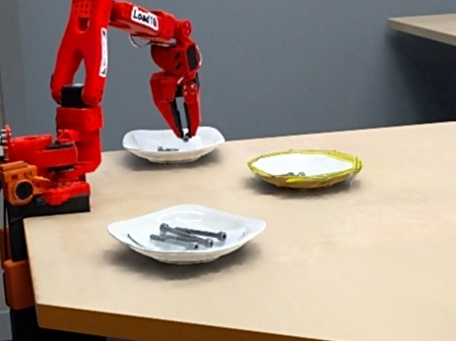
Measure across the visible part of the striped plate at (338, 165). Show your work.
Physical span ≈ 13.7 cm
Edge pixels: (250, 168), (359, 171)
Apparent span = √((359 − 250)² + (171 − 168)²) = 109 px
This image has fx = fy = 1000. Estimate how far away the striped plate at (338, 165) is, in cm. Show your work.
Depth = focal length × physical span / apparent span = 1000 × 13.7 / 109 = 125.7 cm
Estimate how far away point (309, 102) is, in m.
3.074
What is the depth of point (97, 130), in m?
1.259
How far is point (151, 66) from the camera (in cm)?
296.5
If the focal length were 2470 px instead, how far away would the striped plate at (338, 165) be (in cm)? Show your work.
Depth = focal length × physical span / apparent span = 2470 × 13.7 / 109 = 310.4 cm
